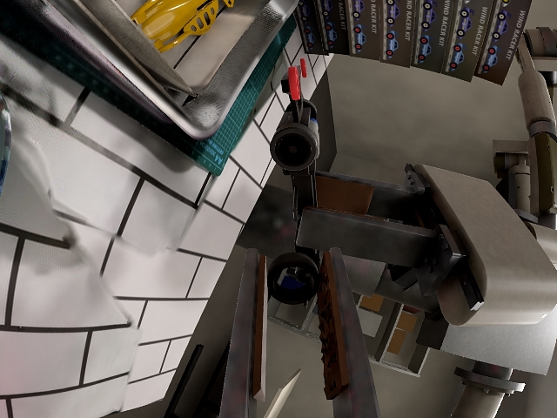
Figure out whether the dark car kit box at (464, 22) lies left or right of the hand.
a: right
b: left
a: right
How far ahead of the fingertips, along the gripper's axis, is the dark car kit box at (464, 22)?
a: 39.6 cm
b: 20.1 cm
b: 20.1 cm
